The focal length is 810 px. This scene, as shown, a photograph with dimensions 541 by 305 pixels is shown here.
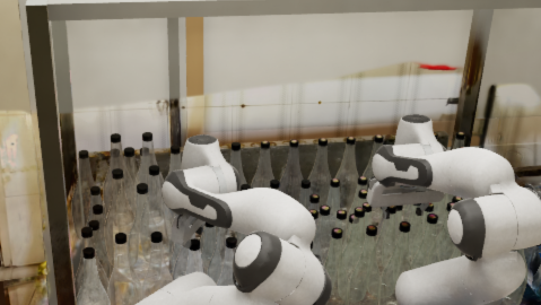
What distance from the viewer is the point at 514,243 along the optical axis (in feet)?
5.056

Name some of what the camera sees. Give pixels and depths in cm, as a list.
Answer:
- bottle [361,277]: 217.9 cm

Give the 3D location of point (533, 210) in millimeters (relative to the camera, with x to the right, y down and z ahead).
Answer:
(500, 111, 1542)

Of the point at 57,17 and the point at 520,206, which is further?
the point at 57,17

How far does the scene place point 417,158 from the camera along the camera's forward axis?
5.820 feet

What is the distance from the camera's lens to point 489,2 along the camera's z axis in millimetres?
1821

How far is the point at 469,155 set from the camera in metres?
1.645

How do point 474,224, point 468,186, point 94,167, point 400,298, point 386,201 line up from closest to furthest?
1. point 474,224
2. point 468,186
3. point 400,298
4. point 386,201
5. point 94,167

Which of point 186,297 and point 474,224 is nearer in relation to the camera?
point 474,224

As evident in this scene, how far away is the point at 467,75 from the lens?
268.8cm

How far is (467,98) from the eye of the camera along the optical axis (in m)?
2.707

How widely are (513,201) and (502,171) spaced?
0.234ft

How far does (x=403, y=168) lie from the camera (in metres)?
1.808

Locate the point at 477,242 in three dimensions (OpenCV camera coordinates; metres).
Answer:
(0.389, 0.169, 1.526)

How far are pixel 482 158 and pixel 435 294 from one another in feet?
1.113

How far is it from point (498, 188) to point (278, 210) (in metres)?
0.433

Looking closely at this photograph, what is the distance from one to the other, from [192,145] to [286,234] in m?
0.418

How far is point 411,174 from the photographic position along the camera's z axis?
1.781 metres
